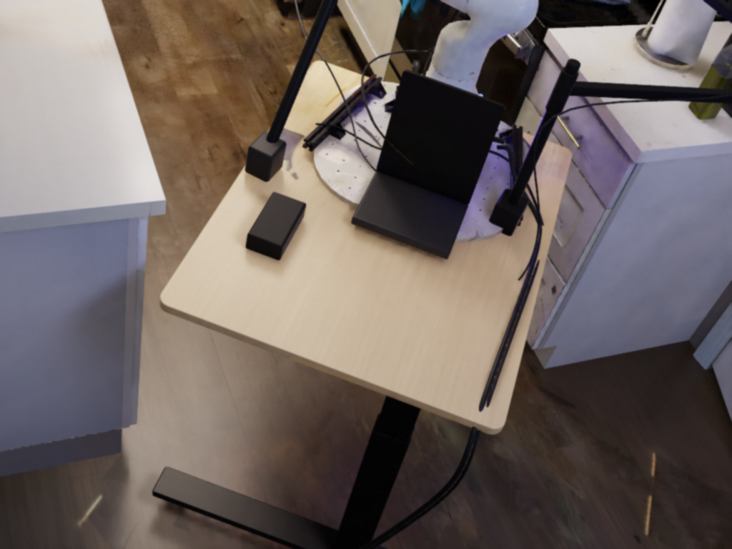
how about the black cable @ (533, 277), is it farther than 4.3 m from the camera
[1] No
[2] Yes
=> [1] No
What is the Euclidean distance between the power brick @ (277, 231) and the black cable @ (533, 277)?
[1] 0.54 m
[2] 0.25 m
=> [1] 0.54 m
Which has the larger distance to the camera, the paper towel holder @ (658, 61) or the laptop @ (427, 221)?
[1] the paper towel holder
[2] the laptop
=> [1] the paper towel holder
the depth at the power brick @ (277, 231)?
[1] 7.00 m
[2] 2.94 m
[3] 4.54 m
[4] 1.91 m
=> [4] 1.91 m
Tell me how far into the scene the surface at (452, 339) sits, measured from the camera.
[1] 0.79 m
[2] 1.21 m
[3] 1.87 m
=> [3] 1.87 m
